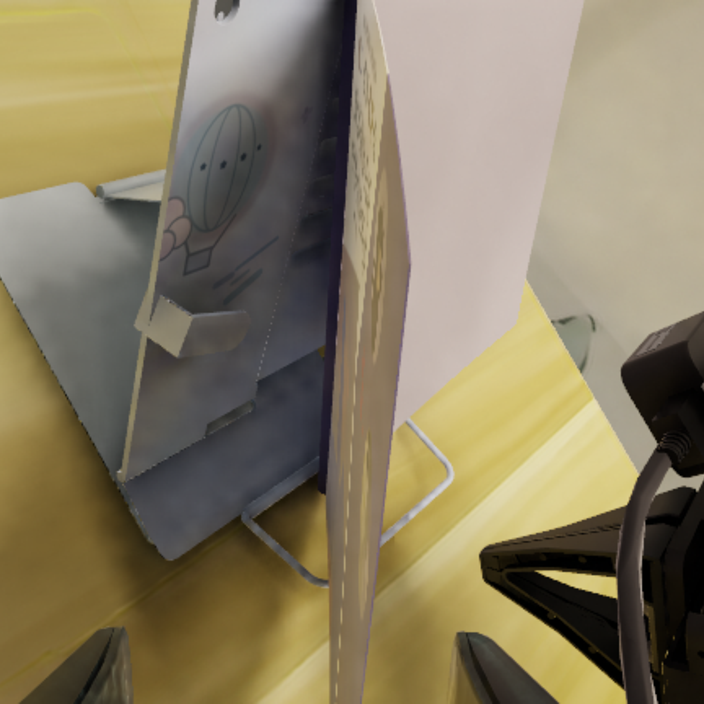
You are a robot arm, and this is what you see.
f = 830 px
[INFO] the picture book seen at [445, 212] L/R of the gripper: Right.
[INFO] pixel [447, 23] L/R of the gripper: Right.
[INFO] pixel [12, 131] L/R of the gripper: Left.
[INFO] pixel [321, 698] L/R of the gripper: Right.
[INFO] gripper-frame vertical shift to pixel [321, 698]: Down 19 centimeters.
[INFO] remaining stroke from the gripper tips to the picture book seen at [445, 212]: 29 centimeters.
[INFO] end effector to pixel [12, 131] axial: 29 centimeters.
